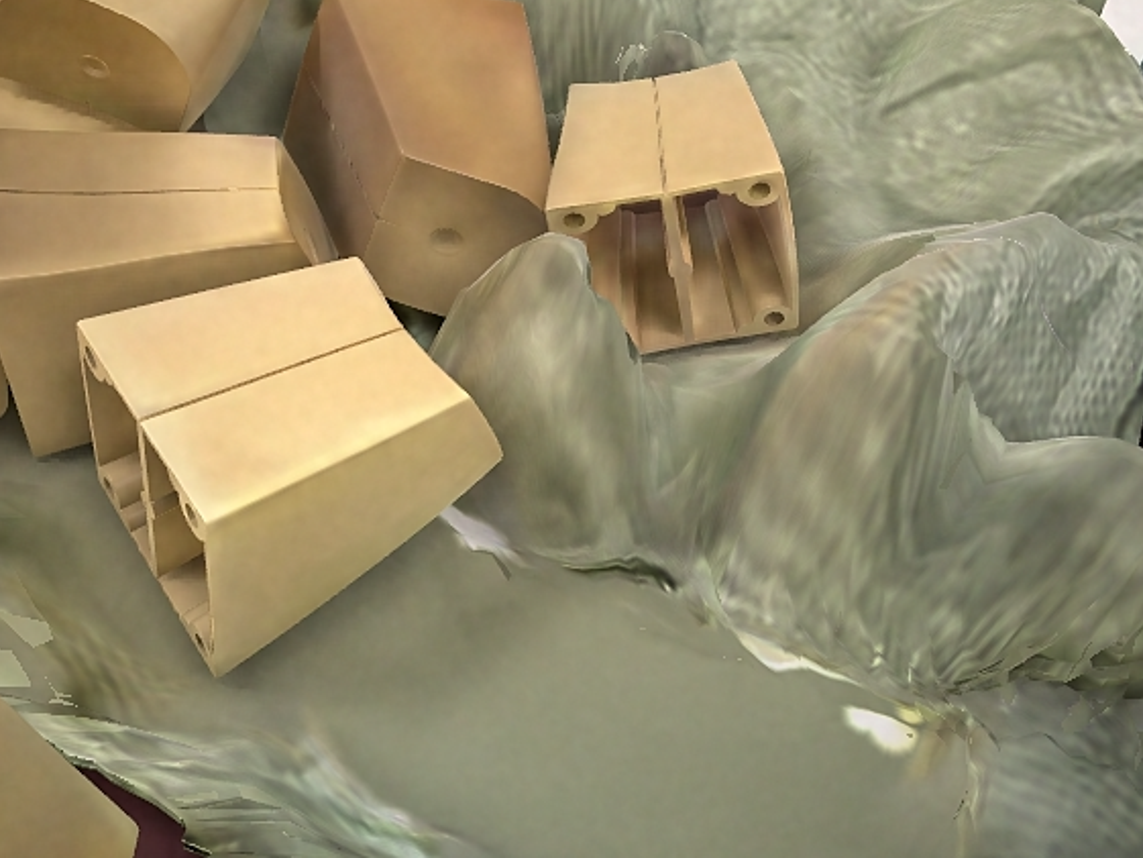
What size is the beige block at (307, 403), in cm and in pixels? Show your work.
Physical size ≈ 7.4 cm
Opposite edges: (120, 516), (414, 340)
Size in pixels = sqrt((414 - 120)^2 + (516 - 340)^2) = 343 px
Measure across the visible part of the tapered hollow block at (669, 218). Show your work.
Physical size ≈ 6.9 cm
Opposite edges: (646, 79), (690, 344)
Size in pixels = sqrt((690 - 646)^2 + (344 - 79)^2) = 269 px
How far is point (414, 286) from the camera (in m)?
0.35
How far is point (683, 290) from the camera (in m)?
0.36
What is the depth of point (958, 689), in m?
0.31
